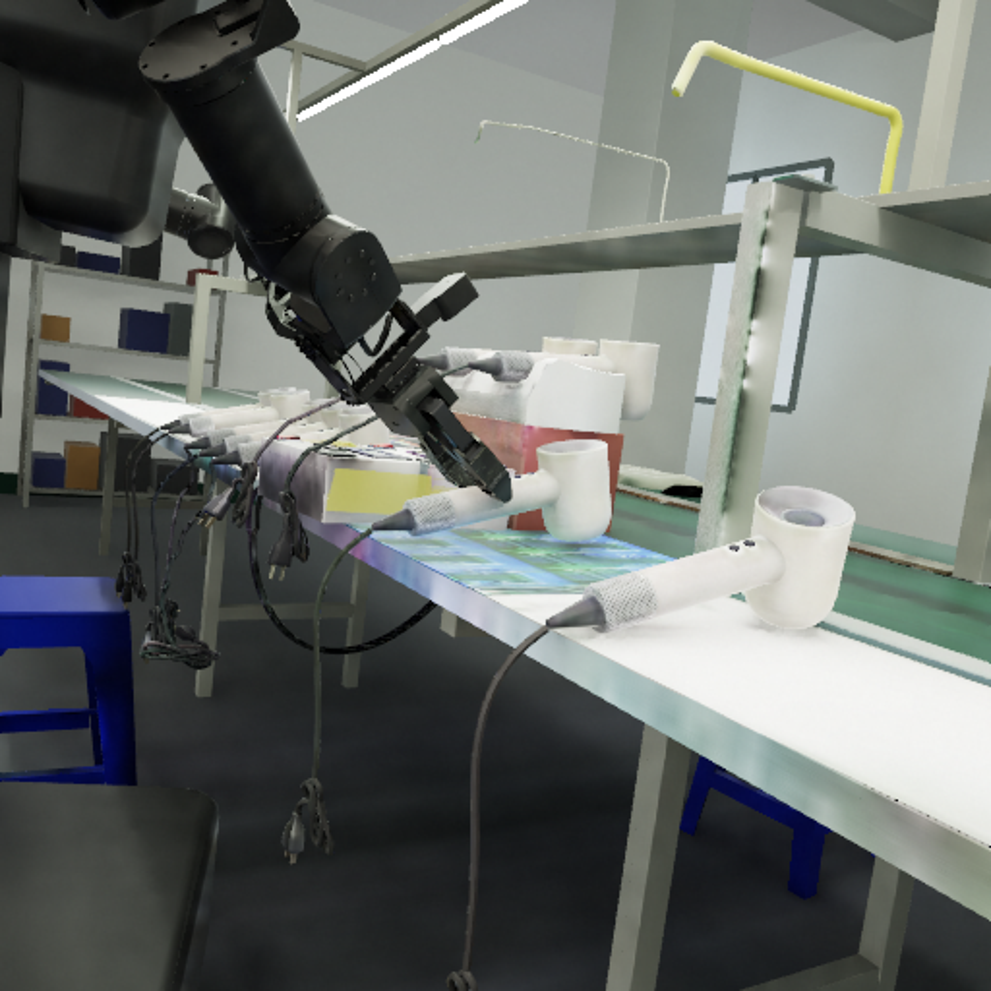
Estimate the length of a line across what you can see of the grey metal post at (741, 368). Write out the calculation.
Real size: about 5.7 cm
Opposite edges: (720, 365), (775, 374)
Size in pixels = sqrt((775 - 720)^2 + (374 - 365)^2) = 56 px
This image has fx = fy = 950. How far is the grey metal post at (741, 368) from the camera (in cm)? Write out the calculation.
Depth = focal length * real size / size in pixels = 950 * 5.7 / 56 = 96.7 cm
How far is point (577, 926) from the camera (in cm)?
181.8
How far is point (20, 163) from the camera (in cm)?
100.9
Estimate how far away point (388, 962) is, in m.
1.632
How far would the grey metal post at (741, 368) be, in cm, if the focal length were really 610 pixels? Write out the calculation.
Depth = focal length * real size / size in pixels = 610 * 5.7 / 56 = 62.1 cm
